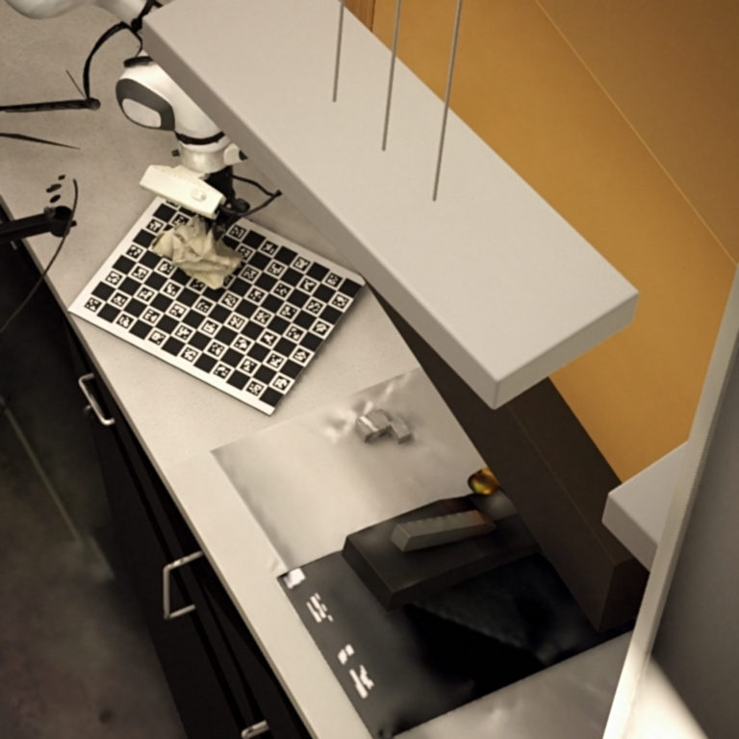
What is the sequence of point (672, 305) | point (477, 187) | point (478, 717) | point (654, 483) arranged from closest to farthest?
point (654, 483), point (477, 187), point (672, 305), point (478, 717)

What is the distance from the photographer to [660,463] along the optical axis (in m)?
2.526

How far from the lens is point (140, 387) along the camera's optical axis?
4.385 metres

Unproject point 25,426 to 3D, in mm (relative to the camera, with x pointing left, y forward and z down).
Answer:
(656, 5373, 109)

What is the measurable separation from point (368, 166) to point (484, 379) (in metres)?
0.260

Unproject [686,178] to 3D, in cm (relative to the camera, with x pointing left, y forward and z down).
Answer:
(-34.4, 305.4, -20.7)

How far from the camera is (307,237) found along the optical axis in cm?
458.2

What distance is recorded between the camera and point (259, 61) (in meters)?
2.780

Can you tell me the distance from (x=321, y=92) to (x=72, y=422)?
2.702 meters

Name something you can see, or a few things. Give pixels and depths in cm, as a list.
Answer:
- small block (378,422): 434.4 cm
- cream cloth (173,245): 440.4 cm
- dark grey block (421,567): 408.1 cm

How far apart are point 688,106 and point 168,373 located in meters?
1.480

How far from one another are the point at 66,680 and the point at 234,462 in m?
0.914

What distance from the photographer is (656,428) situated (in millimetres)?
3317

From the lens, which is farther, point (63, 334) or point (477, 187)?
point (63, 334)

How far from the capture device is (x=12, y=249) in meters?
5.622

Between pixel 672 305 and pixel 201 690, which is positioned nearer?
pixel 672 305

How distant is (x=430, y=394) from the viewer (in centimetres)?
441.2

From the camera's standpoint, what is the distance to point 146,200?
460.5 cm
